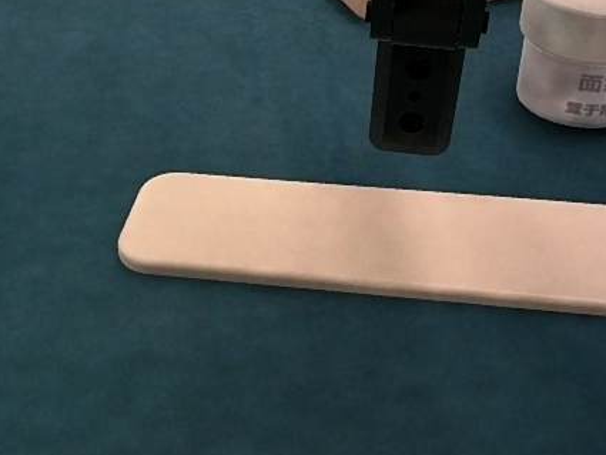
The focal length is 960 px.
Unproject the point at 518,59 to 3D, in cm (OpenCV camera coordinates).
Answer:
(9.1, -7.1, 41.0)

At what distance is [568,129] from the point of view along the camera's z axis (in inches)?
14.47

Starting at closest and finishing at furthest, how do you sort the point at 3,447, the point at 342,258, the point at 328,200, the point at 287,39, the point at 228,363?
the point at 3,447
the point at 228,363
the point at 342,258
the point at 328,200
the point at 287,39

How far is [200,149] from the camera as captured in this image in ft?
1.170

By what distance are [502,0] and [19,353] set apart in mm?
289

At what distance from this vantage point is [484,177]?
343 mm

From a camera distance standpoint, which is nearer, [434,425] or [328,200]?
[434,425]

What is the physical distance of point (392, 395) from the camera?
0.262 meters

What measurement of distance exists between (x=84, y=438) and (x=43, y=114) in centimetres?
16.7

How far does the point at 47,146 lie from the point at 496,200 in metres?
0.166

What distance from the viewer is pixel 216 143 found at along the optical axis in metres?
0.360

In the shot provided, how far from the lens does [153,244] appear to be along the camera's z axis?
30.5 cm

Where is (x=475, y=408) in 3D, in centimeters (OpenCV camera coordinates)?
(4.6, 4.9, 25.9)

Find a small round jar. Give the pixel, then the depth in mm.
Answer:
[585,101], 357 mm

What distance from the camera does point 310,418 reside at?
0.255m

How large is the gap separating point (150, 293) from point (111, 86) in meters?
0.130

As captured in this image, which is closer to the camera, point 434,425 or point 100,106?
point 434,425

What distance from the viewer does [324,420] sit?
0.836ft
